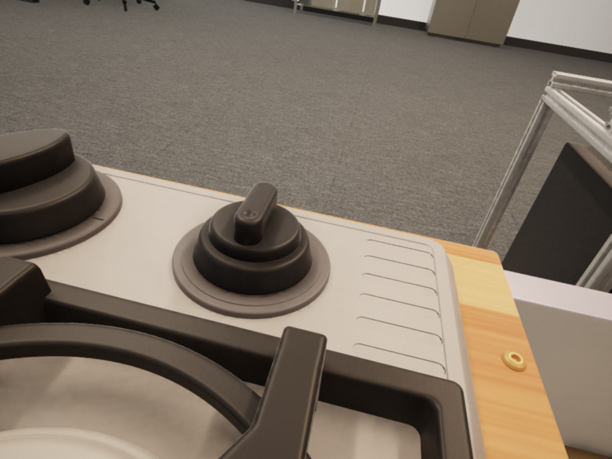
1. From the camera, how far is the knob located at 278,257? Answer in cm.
Approx. 10.9 centimeters
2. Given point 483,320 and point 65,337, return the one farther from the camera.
Point 483,320
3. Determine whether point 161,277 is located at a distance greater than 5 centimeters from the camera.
Yep
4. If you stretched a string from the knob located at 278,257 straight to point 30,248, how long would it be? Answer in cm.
Approx. 7.1 centimeters
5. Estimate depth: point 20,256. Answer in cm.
Approx. 11.0 centimeters
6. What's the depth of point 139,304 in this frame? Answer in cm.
Approx. 9.0 centimeters
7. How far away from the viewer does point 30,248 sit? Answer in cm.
Approx. 11.2 centimeters
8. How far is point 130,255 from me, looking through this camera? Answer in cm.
Approx. 11.8 centimeters
